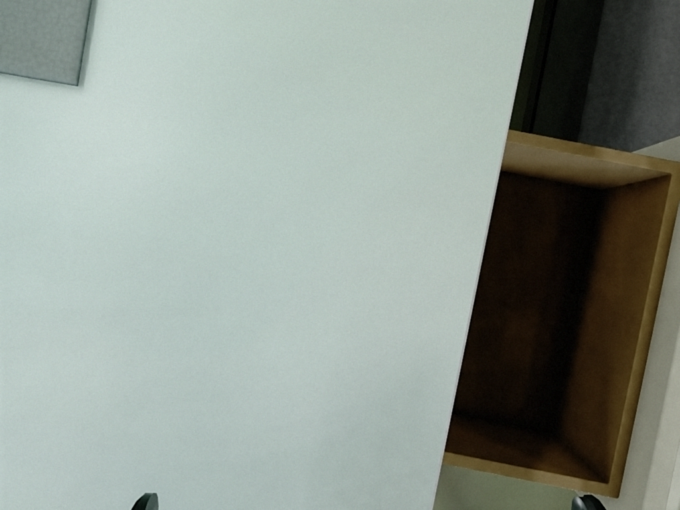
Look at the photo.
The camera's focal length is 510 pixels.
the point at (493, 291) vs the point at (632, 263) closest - the point at (632, 263)
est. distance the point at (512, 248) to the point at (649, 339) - 14.7 centimeters
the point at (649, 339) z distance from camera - 39.3 centimeters
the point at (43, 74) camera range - 16.2 centimeters
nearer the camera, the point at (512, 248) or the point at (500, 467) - the point at (500, 467)
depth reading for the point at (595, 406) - 43.6 centimeters
